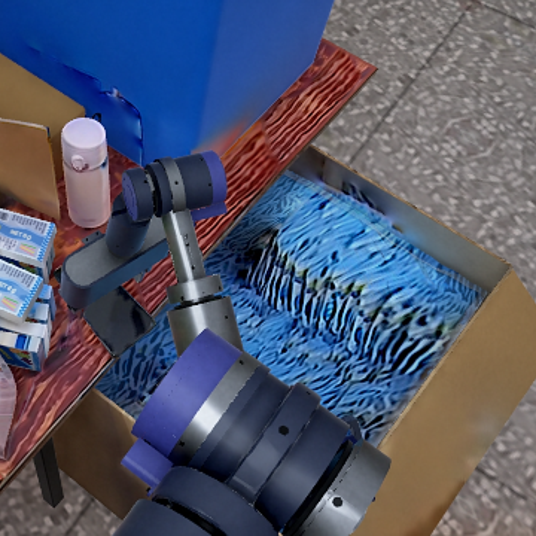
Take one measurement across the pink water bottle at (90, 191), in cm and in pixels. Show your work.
Physical size ≈ 6.3 cm
Endpoints: (67, 193), (110, 190)
Size in the image = √((110 - 67)² + (193 - 190)²) = 43 px
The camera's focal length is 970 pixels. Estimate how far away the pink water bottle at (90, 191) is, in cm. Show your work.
Distance = focal length · physical size / size in the image = 970 · 6.3 / 43 = 142.1 cm
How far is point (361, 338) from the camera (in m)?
1.548
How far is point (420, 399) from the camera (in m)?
1.428
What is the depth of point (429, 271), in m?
1.637
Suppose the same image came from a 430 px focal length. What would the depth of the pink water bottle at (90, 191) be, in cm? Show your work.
Distance = focal length · physical size / size in the image = 430 · 6.3 / 43 = 63.0 cm
